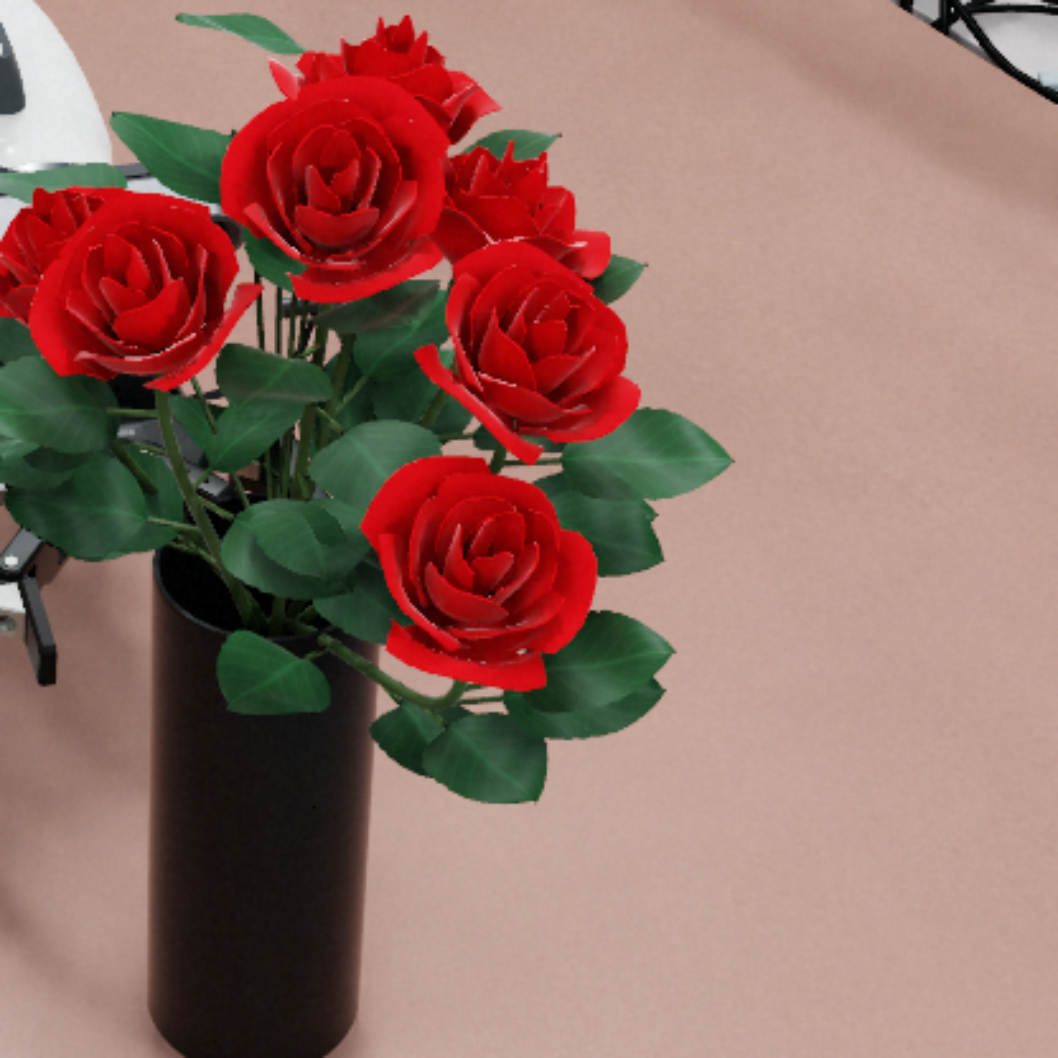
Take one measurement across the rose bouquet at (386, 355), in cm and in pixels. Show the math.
Actual size ≈ 16.8 cm
Endpoints: (216, 569), (546, 156)
Apparent size = sqrt((546 - 216)^2 + (569 - 156)^2) = 529 px
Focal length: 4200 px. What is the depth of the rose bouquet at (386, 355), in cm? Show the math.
Distance from the camera = focal length * actual size / apparent size = 4200 * 16.8 / 529 = 133.4 cm
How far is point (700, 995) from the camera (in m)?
1.567
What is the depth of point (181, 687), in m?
1.419
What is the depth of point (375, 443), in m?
1.312
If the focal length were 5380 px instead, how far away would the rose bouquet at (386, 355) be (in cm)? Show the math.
Distance from the camera = focal length * actual size / apparent size = 5380 * 16.8 / 529 = 170.9 cm
